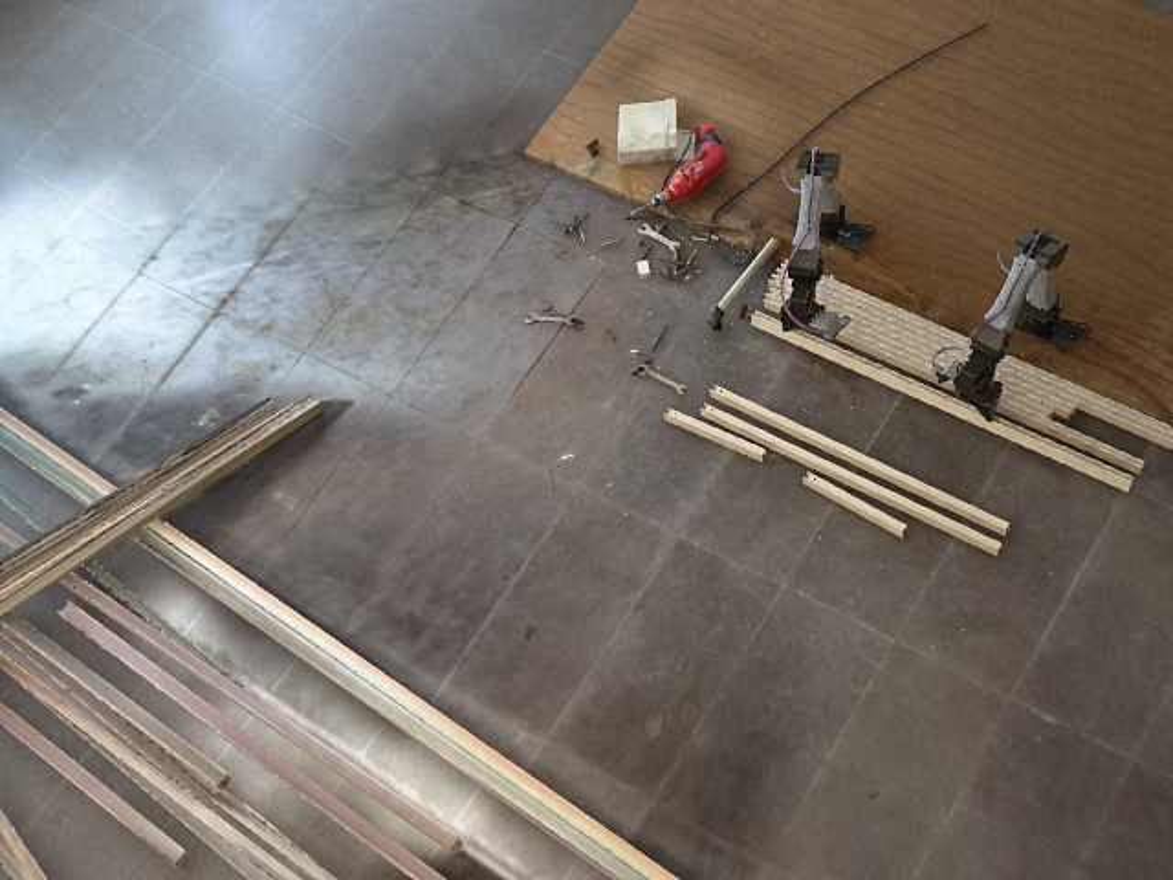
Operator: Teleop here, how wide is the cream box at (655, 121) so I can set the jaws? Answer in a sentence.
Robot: The width of the cream box at (655, 121) is 0.16 m.
